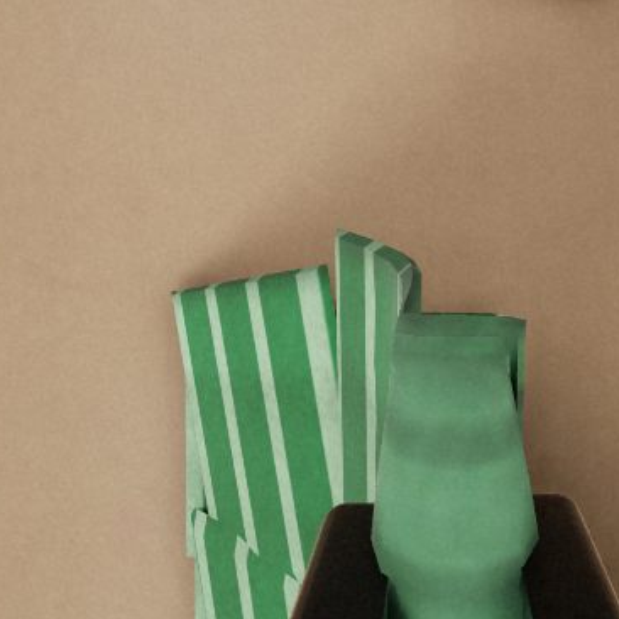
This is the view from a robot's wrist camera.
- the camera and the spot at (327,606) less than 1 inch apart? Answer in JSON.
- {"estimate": false}
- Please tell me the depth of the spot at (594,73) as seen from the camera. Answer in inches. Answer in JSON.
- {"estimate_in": 7.8}
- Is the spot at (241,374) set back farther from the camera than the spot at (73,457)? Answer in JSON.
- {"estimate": false}
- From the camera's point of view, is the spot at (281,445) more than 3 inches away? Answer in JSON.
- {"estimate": true}
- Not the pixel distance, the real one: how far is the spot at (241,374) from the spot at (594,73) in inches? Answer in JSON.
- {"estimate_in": 5.2}
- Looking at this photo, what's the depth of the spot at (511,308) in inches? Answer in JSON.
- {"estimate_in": 8.4}
